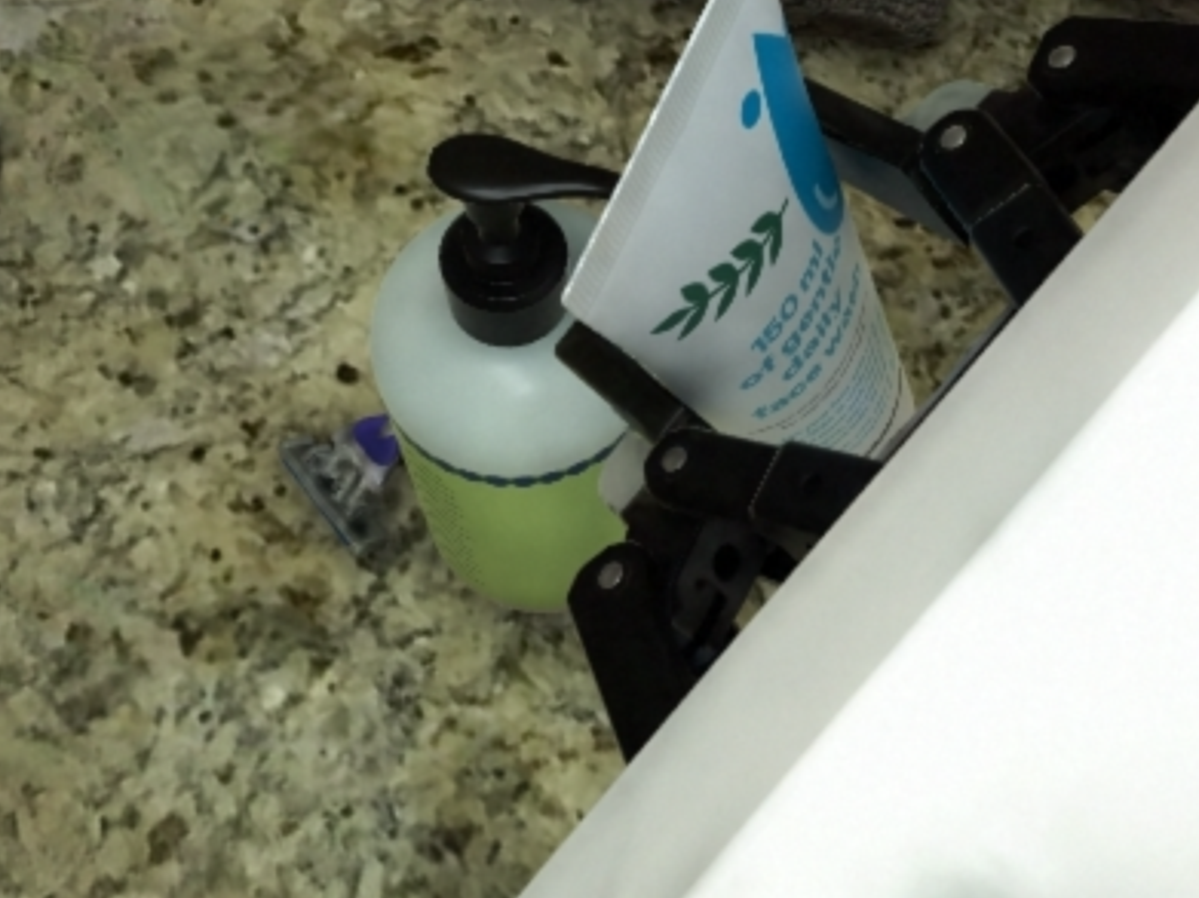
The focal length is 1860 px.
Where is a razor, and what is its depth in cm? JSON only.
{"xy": [335, 470], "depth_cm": 50.8}
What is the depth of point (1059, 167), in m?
0.268
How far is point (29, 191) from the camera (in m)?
0.569
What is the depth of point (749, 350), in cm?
28.2
